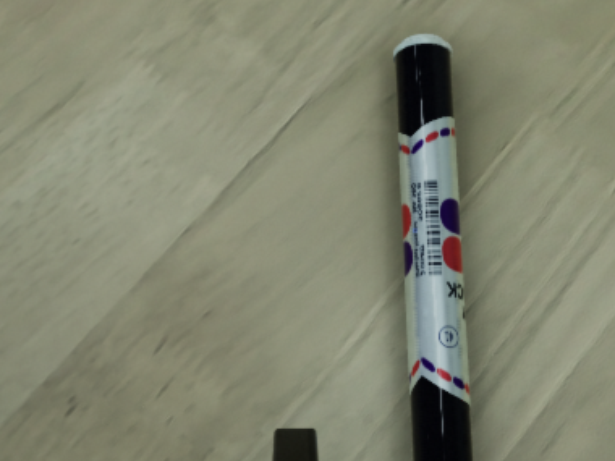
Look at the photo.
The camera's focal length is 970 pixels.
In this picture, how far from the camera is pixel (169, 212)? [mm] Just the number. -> 263
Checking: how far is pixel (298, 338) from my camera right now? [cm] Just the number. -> 25.2
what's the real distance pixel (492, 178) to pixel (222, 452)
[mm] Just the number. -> 104
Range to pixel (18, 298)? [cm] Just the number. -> 25.4
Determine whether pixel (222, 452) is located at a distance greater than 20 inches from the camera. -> No
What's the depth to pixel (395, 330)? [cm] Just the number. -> 25.3
